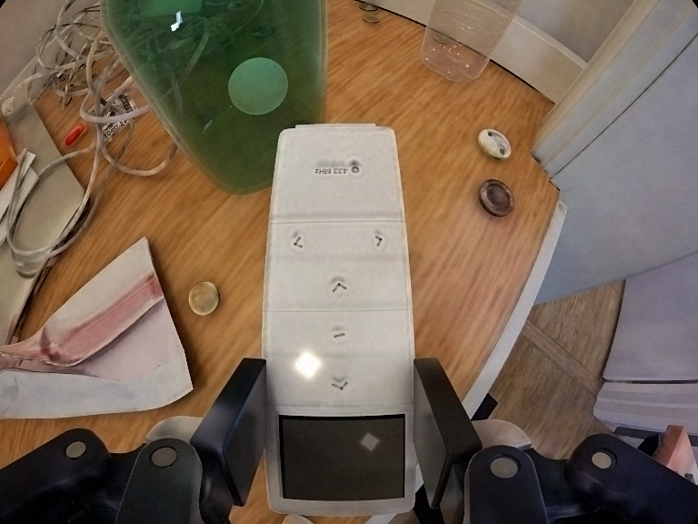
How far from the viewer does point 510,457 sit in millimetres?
37

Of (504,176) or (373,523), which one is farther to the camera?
(504,176)

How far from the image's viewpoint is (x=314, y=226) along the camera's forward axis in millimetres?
89

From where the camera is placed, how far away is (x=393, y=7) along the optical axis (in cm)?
23.8

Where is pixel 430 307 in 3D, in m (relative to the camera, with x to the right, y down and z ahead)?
(0.046, 0.026, 0.163)

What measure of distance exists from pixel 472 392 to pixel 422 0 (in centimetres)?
34.9

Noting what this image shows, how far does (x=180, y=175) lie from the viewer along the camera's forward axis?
0.584 feet

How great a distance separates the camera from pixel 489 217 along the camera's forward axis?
18.1cm

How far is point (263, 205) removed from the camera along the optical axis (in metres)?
0.175

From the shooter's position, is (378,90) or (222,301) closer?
(222,301)

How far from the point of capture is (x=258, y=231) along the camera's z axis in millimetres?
170

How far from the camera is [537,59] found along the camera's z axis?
0.641ft

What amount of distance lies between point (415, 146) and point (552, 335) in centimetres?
106.2

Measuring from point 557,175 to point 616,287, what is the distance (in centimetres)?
133.7

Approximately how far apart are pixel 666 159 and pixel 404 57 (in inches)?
8.89

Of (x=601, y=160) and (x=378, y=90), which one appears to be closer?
(x=601, y=160)

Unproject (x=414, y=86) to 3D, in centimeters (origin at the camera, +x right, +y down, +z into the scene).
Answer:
(5.4, -14.3, 21.0)
